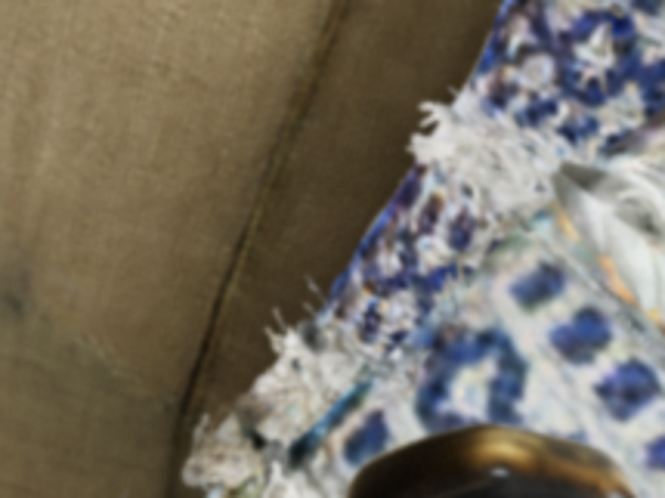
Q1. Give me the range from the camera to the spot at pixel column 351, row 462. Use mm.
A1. Its depth is about 208 millimetres.

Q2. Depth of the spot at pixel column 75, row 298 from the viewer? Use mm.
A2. I'd estimate 451 millimetres.

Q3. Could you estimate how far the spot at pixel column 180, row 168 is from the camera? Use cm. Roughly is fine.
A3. The spot at pixel column 180, row 168 sits about 42 centimetres away.

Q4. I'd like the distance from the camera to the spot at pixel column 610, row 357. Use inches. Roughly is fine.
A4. Approximately 7 inches.

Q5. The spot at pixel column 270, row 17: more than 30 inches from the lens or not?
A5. no

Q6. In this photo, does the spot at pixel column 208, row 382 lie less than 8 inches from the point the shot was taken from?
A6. no

